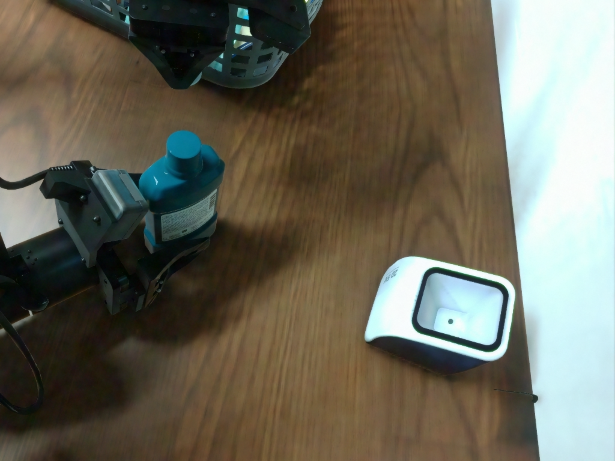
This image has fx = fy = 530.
depth of the surface at <149, 349> approximately 19.2 in
depth of the barcode scanner at <473, 320> approximately 20.3 in
depth of the surface at <433, 131> approximately 27.1 in
